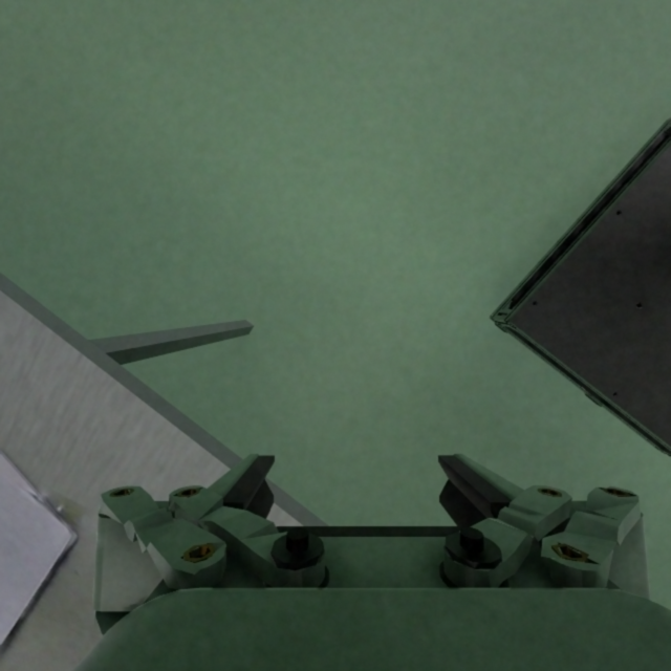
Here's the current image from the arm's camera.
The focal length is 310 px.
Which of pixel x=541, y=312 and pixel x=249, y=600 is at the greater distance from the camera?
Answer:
Pixel x=541, y=312 is deeper.
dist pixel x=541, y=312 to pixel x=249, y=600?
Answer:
Around 0.761 m, point to point.
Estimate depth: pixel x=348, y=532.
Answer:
Around 0.077 m.
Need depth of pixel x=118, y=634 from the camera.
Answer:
About 0.040 m.
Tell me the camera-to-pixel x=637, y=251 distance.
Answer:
Its depth is about 0.612 m.
